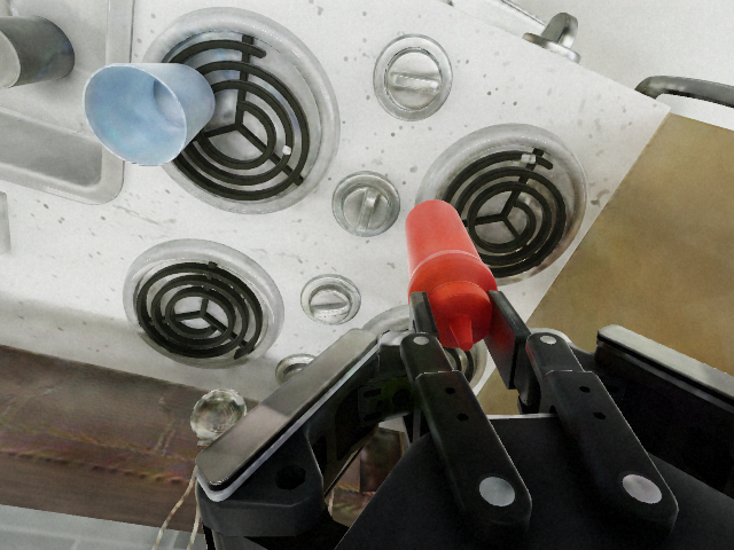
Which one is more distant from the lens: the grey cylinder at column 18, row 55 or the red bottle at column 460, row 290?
the grey cylinder
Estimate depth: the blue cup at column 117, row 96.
23.7 centimeters
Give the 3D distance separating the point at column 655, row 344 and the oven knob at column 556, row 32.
28.4 centimeters
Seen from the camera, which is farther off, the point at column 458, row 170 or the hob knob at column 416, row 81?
the point at column 458, row 170
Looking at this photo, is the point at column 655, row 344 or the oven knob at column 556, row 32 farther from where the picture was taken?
the oven knob at column 556, row 32
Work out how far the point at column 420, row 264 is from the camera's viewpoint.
17.7 centimeters
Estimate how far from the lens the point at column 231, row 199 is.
31.9 centimeters
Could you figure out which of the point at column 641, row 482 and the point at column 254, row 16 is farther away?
the point at column 254, row 16
